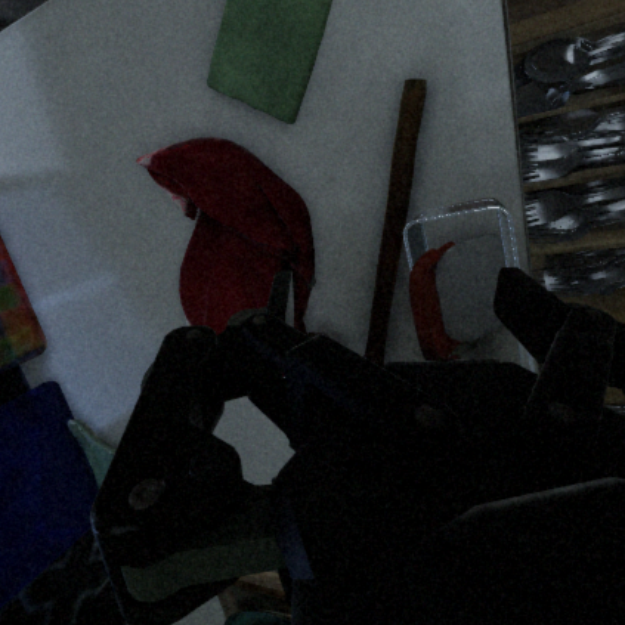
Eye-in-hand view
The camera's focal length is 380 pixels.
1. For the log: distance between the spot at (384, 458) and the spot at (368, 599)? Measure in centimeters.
roughly 3.1 cm
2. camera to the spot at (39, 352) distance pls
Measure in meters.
0.511 m or so.
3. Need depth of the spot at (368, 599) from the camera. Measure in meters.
About 0.044 m.
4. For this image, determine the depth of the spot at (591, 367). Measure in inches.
Approximately 3.3 in.
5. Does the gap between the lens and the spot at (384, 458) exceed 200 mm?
nope
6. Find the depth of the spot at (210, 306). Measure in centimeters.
It's about 34.5 cm away.
